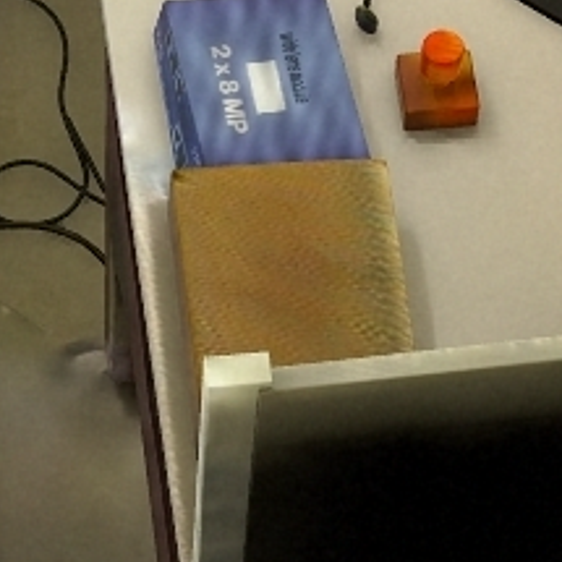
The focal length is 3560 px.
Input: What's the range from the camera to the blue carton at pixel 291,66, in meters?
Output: Estimated at 3.3 metres.
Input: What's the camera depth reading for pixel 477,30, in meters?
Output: That's 3.4 metres.
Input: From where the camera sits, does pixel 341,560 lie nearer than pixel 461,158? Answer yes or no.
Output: yes
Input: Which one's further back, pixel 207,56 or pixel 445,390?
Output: Pixel 207,56 sits farther back.
